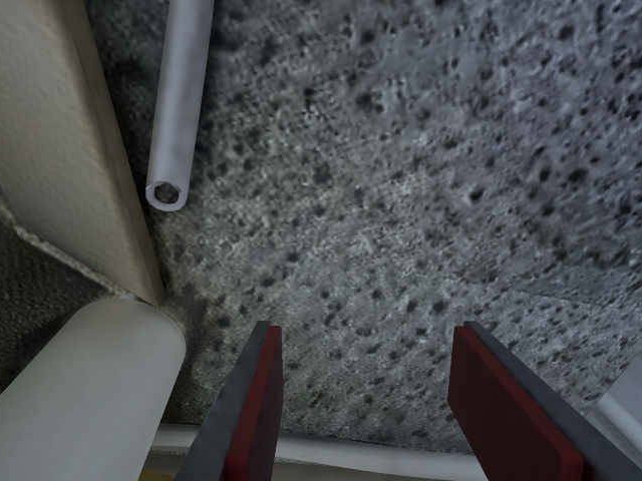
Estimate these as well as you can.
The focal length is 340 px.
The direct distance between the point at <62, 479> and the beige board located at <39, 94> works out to fifteen centimetres.
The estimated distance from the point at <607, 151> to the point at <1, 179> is thirty-one centimetres.
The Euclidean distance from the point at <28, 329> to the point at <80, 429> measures twelve centimetres.
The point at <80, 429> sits fourteen centimetres from the camera.
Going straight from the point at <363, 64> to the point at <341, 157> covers five centimetres.
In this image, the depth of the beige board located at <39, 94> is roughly fourteen centimetres.
